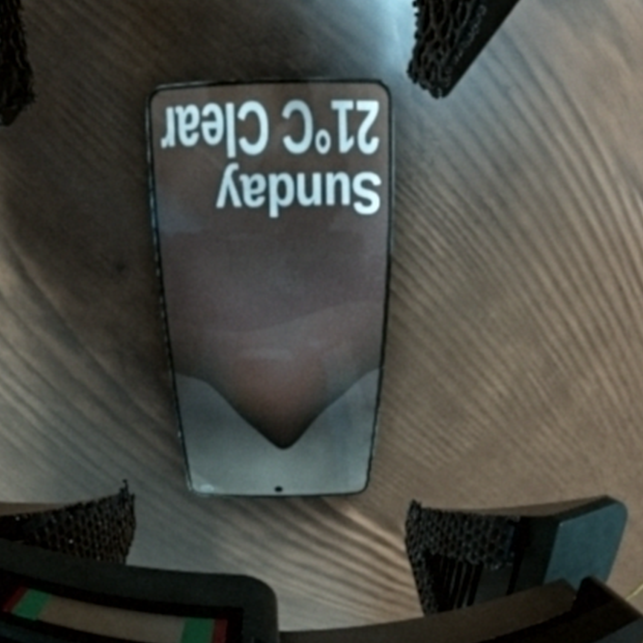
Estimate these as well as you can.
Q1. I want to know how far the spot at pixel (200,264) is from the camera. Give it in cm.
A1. Approximately 13.3 cm.

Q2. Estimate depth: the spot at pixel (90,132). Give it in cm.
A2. Approximately 12.0 cm.

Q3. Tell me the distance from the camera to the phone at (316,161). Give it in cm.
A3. Approximately 12.4 cm.

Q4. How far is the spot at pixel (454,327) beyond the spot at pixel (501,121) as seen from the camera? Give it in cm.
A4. Approximately 3.0 cm.

